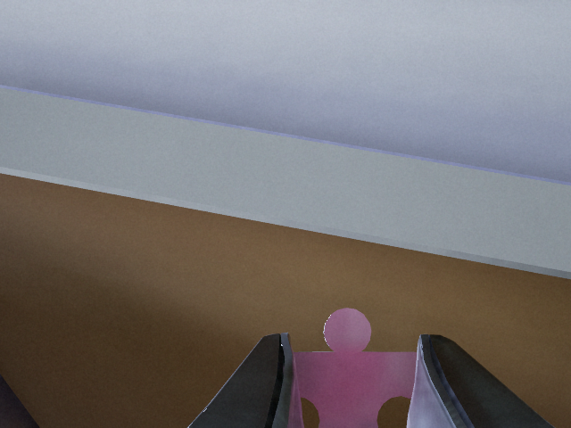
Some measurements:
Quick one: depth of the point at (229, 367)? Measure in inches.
6
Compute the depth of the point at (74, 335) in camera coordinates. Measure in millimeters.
167
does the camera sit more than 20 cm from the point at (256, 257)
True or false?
False.
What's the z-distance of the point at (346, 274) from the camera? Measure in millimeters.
122
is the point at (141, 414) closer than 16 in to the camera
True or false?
True.
